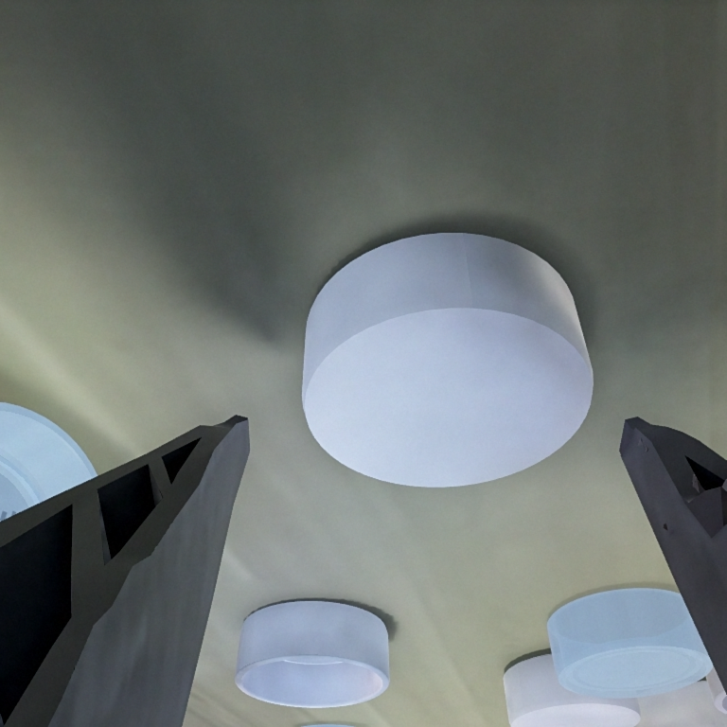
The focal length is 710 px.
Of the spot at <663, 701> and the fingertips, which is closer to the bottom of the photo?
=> the spot at <663, 701>
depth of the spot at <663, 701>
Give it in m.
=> 0.190 metres
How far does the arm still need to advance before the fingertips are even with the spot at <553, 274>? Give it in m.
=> 0.006 metres
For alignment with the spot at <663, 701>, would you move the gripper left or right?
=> right
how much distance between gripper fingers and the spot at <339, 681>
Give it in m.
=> 0.113 metres
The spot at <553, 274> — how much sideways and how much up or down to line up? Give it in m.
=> right by 0.013 metres / up by 0.018 metres
